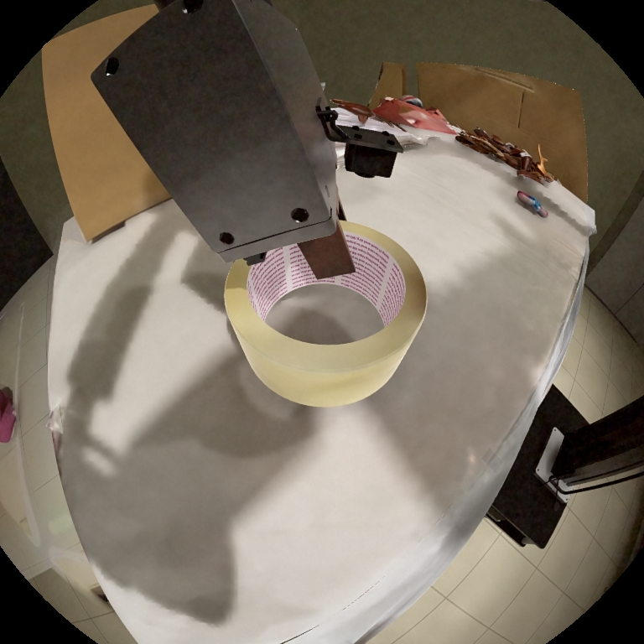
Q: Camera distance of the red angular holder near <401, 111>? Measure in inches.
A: 23.9
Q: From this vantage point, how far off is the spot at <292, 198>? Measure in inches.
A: 2.8
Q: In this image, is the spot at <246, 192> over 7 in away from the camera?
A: no
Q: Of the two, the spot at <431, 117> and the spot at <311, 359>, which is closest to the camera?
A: spot at <311, 359>
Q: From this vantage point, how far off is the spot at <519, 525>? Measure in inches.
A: 16.6
